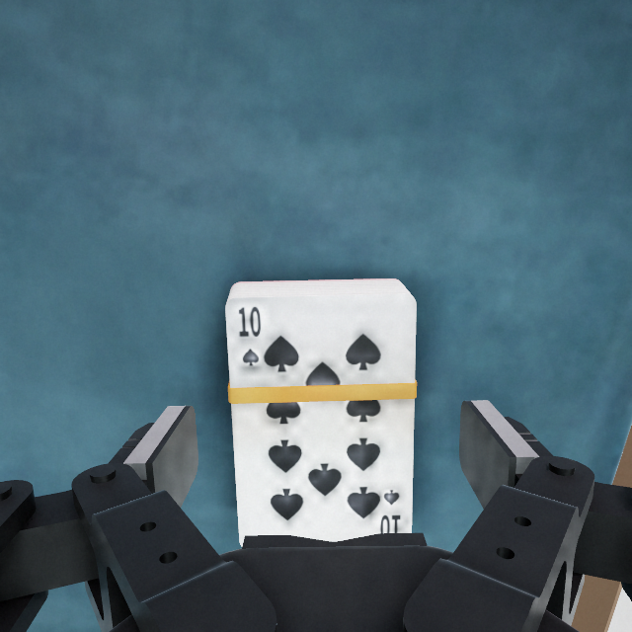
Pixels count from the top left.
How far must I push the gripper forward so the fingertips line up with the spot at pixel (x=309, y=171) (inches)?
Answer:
0.9
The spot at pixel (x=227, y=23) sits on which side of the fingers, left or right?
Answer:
left
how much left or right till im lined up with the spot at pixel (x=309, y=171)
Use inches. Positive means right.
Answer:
-0.2
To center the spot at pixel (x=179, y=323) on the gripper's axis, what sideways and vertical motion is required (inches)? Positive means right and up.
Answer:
[-2.0, 1.1]
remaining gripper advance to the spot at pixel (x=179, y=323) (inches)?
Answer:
0.8
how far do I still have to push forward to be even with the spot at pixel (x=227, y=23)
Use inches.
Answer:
0.9
